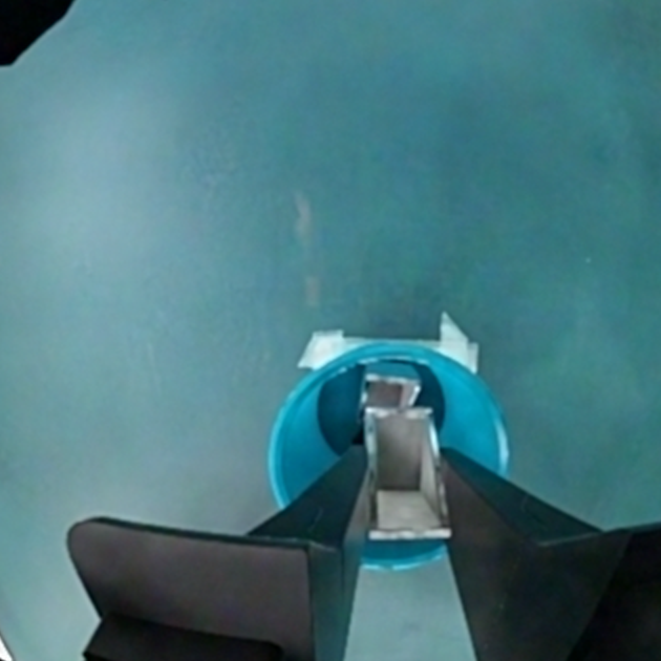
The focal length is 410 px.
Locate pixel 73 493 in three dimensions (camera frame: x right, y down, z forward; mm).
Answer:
(-149, 87, 191)

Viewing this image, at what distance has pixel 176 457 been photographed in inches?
7.25

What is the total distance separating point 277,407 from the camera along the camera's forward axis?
7.03 inches

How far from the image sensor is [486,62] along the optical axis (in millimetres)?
160

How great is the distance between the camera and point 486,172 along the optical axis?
16.5 cm

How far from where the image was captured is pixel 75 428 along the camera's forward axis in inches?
7.39

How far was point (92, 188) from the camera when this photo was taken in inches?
7.00

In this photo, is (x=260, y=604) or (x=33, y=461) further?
(x=33, y=461)

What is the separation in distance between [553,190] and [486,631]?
17.6cm

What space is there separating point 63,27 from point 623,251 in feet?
1.119

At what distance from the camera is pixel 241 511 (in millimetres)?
184

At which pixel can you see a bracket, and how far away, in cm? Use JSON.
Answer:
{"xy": [411, 432], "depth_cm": 11.2}

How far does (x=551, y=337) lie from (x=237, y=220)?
148 millimetres

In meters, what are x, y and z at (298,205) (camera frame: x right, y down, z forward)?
(-0.014, -0.054, 0.172)

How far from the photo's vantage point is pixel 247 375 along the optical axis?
17.9 cm

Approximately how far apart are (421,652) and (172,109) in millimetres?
320

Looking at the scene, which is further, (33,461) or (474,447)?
(33,461)
